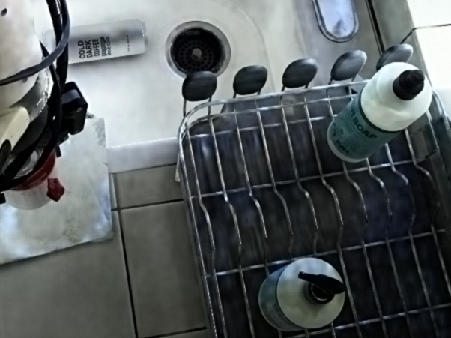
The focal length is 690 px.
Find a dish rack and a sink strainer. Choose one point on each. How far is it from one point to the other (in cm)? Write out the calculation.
Dish rack: at (443, 135), depth: about 82.8 cm
Sink strainer: at (207, 57), depth: about 117.0 cm
Difference in the image plane: about 31.7 cm
Depth difference = 117.0 - 82.8 = 34.2 cm
Distance = sqrt(difference in the image plane^2 + depth difference^2) = sqrt(31.7^2 + 34.2^2) = 46.6 cm
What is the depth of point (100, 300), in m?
0.81
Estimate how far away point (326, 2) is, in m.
0.97
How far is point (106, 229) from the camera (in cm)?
82.7
